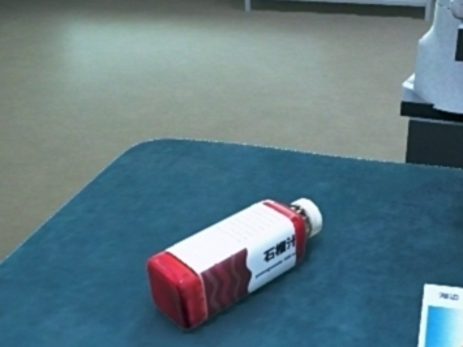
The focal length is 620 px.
**Question:** I need the width of the juice bottle at (210,269).
A. 7.2 cm B. 68.2 cm C. 32.3 cm D. 15.3 cm
**Answer:** A

**Question:** Actual length of the juice bottle at (210,269), please.
A. 17.3 cm B. 26.4 cm
**Answer:** A

